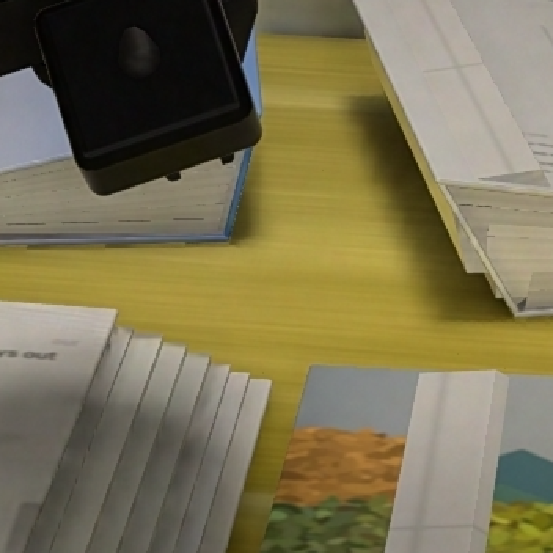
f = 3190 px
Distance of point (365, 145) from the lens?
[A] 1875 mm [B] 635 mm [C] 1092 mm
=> C
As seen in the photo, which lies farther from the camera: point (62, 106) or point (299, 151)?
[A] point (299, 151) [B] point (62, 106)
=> A
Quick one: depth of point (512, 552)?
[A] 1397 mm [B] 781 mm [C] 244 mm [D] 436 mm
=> B
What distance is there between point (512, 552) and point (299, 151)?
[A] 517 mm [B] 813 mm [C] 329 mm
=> C
